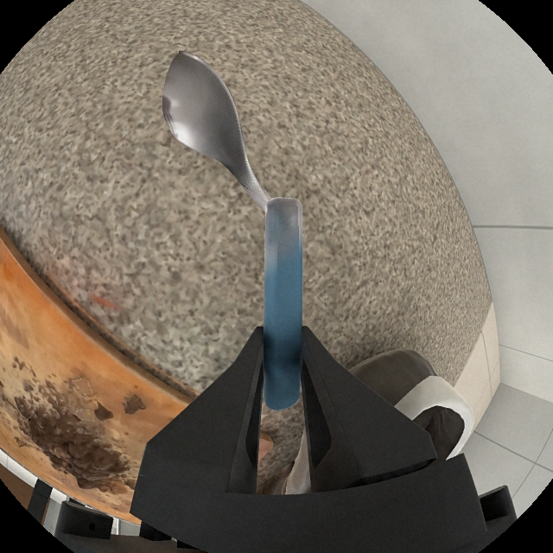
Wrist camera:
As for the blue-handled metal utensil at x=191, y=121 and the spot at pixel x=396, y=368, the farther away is the spot at pixel x=396, y=368.
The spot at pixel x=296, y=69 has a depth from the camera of 15.2 cm.
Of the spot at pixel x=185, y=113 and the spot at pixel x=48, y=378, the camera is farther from the spot at pixel x=48, y=378.
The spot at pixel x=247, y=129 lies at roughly 14.6 cm from the camera.
